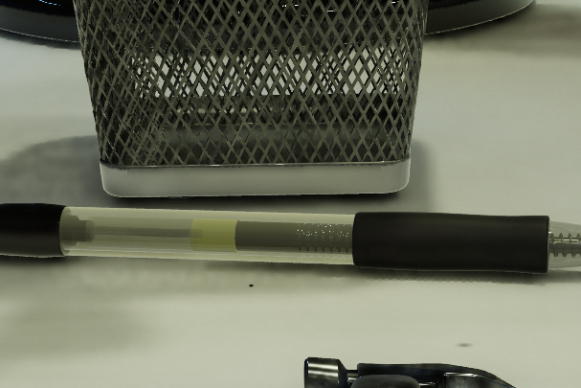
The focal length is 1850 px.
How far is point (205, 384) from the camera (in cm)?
30.9
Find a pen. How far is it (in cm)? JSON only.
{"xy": [531, 245], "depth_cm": 35.5}
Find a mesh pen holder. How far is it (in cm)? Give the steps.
Location: (175, 152)
Edge pixels: (90, 96), (417, 96)
Apparent size = 417 − 90 = 327 px
True size ≈ 7.2 cm
Depth = focal length × true size / apparent size = 1850 × 7.2 / 327 = 40.7 cm
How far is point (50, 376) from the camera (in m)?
0.314
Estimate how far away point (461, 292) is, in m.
0.352
